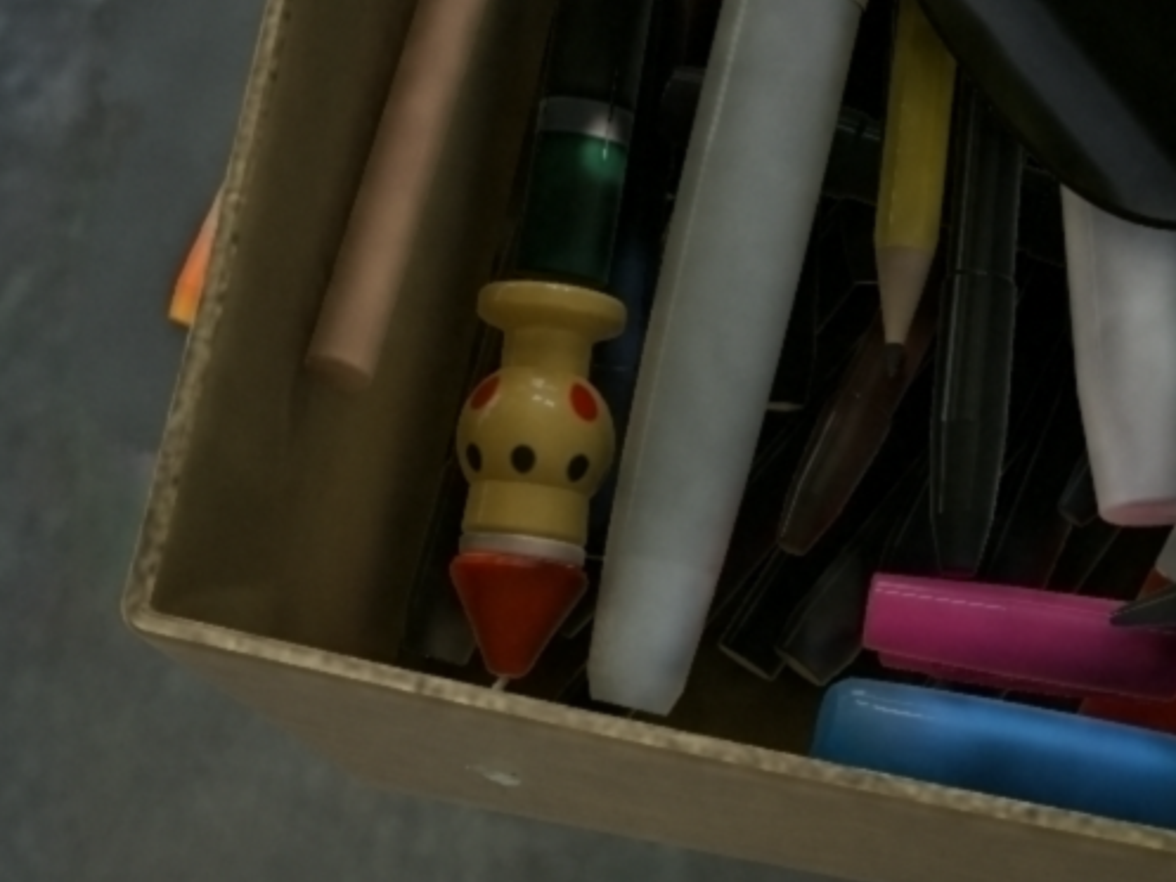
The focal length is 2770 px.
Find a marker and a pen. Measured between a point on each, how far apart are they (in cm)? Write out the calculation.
Marker: pixel (642, 653), depth ~ 29.8 cm
Pen: pixel (526, 441), depth ~ 30.4 cm
Offset in the image plane ~ 2.6 cm
Depth offset = 30.4 - 29.8 = 0.6 cm
Distance = sqrt(offset in the image plane**2 + depth offset**2) = sqrt(2.6**2 + 0.6**2) = 2.7 cm
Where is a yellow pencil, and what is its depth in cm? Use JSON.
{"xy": [933, 93], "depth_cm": 30.4}
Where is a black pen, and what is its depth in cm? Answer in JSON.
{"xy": [966, 299], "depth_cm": 30.0}
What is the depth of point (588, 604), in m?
0.34
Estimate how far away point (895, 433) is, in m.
0.34
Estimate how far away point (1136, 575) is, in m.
0.34
